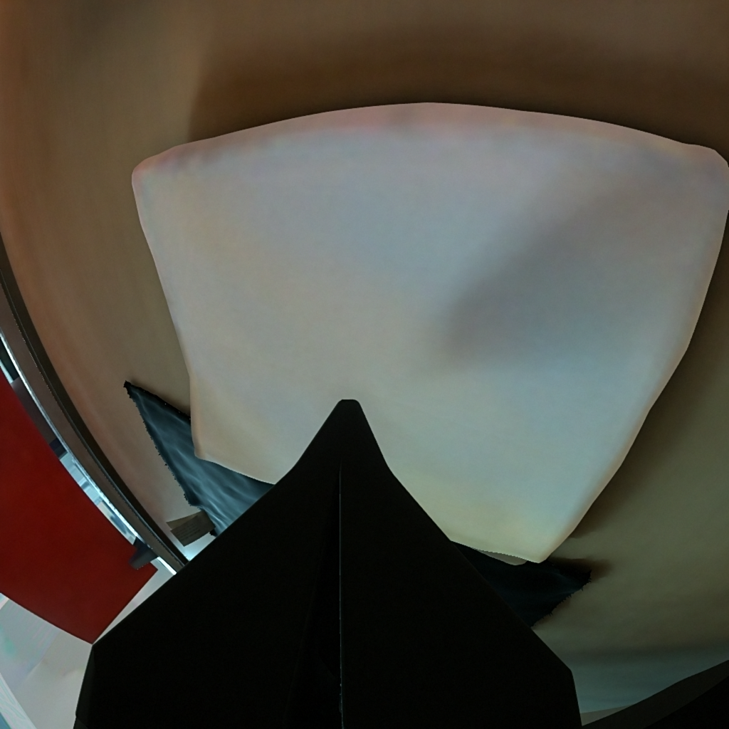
ok so the surface at (x=120, y=100) and the surface at (x=607, y=428), which one is further away from the camera in this shot
Tell me briefly.
The surface at (x=120, y=100).
Give the depth of the folded white towel seen at (x=490, y=340) relative to the camera. Use centimetres. Tell me briefly.
The folded white towel seen at (x=490, y=340) sits about 7.7 centimetres away.
What distance is the surface at (x=379, y=294) from the camera at in centimetres? Tell me briefly.
The depth is 8.3 centimetres.
Estimate, in the real 3D scene, the distance from the surface at (x=308, y=305) to the folded white towel seen at (x=490, y=340). Use centimetres. Tell me briefly.
Looks like 4.6 centimetres.
For my depth test, please say which of the surface at (x=128, y=215) and the surface at (x=416, y=312) is the farther object. Tell me briefly.
The surface at (x=128, y=215) is deeper.
Given 4.6 centimetres, is the surface at (x=308, y=305) nearer the camera than that?
No
